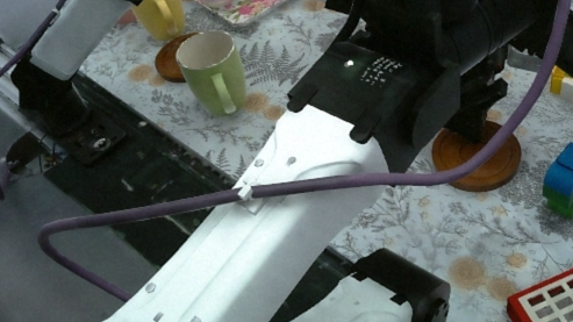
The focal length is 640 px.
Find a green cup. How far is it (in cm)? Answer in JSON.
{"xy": [207, 73], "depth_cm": 84.6}
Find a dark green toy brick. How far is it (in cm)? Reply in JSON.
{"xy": [560, 197], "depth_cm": 68.9}
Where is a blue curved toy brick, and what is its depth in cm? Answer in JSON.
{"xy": [570, 170], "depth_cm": 68.1}
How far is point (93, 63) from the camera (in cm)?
105.1
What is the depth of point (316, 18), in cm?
105.7
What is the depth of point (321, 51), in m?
0.995
